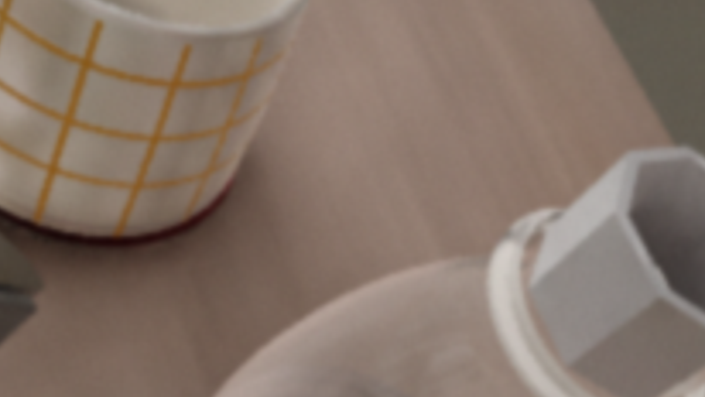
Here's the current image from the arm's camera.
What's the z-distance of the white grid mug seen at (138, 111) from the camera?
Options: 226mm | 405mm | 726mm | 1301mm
226mm
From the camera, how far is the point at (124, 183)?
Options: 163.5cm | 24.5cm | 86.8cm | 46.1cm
24.5cm
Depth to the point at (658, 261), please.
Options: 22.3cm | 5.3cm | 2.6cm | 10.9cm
10.9cm
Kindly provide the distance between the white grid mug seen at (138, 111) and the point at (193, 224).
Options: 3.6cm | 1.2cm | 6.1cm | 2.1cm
6.1cm
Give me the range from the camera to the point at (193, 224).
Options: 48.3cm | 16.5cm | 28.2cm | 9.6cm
28.2cm
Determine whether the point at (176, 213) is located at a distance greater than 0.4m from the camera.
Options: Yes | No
No
